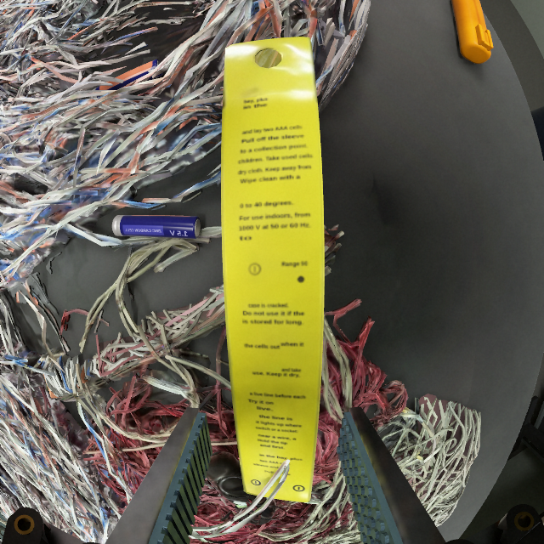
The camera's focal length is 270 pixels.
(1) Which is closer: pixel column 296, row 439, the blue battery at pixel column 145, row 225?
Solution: Pixel column 296, row 439, it seems.
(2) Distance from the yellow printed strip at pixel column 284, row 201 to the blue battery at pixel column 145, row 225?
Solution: Somewhere around 7.0 cm.
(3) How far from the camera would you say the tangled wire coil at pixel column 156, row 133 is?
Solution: About 8.1 cm from the camera.
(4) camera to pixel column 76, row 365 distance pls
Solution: 11.9 cm.
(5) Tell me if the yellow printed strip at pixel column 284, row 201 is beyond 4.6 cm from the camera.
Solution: Yes
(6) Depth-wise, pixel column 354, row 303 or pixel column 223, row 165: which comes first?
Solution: The nearer one is pixel column 223, row 165.
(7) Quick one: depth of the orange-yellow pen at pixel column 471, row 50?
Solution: Approximately 8.9 cm.
